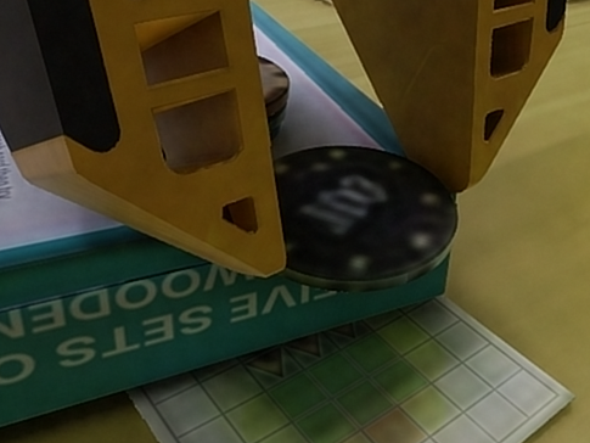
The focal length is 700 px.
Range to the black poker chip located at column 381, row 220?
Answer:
125mm.
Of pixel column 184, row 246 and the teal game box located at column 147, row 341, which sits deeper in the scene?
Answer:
The teal game box located at column 147, row 341.
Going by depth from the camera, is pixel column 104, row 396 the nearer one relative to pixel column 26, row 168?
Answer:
No.
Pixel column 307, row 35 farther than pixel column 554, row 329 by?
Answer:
155mm.
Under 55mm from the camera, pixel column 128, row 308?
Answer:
No.
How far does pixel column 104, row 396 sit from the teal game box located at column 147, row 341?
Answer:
17mm.
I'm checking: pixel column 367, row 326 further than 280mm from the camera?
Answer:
No.
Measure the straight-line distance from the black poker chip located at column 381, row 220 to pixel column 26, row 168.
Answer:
56mm.
